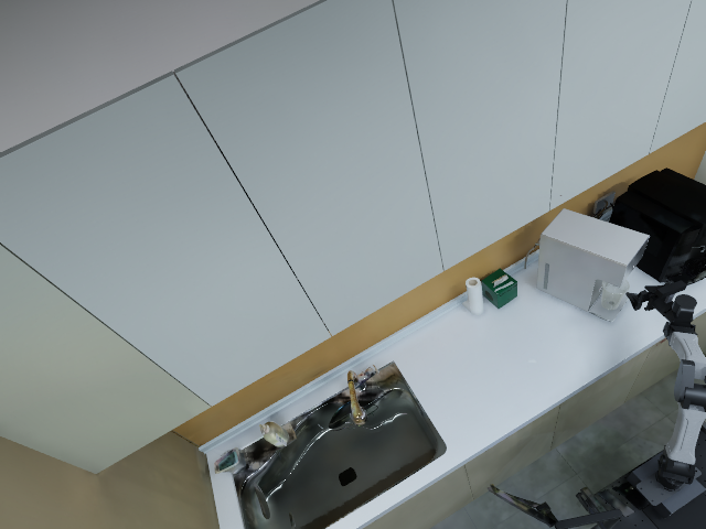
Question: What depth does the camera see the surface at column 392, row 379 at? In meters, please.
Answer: 1.85 meters

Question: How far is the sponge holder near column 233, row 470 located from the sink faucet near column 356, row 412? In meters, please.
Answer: 0.66 meters

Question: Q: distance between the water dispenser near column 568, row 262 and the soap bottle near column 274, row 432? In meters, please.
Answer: 1.40 meters

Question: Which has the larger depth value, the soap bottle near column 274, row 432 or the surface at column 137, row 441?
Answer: the soap bottle near column 274, row 432

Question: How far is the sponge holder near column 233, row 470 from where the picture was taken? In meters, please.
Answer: 1.75 meters

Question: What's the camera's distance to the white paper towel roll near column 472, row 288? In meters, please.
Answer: 1.77 meters

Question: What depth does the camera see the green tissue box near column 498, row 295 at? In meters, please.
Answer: 1.84 meters

